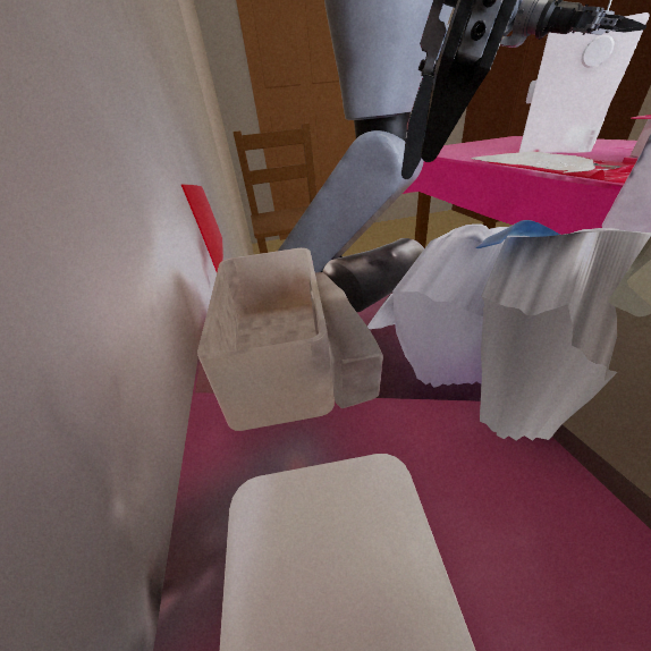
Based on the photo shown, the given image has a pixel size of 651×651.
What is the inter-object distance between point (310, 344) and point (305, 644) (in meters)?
0.107

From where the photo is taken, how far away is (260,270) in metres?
0.264

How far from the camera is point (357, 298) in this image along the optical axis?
26.1 centimetres

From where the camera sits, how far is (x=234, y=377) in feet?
0.507

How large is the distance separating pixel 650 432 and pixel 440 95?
16.2 cm

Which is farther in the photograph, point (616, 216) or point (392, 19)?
point (392, 19)

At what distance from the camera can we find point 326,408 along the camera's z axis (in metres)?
0.179

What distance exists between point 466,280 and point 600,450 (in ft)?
0.322

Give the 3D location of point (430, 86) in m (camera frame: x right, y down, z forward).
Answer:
(0.068, -0.155, 0.199)

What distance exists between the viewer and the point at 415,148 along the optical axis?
0.211m

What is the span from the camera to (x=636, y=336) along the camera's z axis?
0.375ft

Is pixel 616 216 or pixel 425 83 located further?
pixel 616 216

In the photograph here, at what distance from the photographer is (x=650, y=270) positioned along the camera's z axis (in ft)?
0.331

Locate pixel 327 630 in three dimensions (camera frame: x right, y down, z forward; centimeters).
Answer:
(0.0, 9.6, 9.2)

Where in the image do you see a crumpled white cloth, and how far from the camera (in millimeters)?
(552, 362), 120 millimeters

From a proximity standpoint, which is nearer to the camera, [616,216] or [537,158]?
[616,216]

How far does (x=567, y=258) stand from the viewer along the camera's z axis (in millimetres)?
116

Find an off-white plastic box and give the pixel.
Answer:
[248,313]
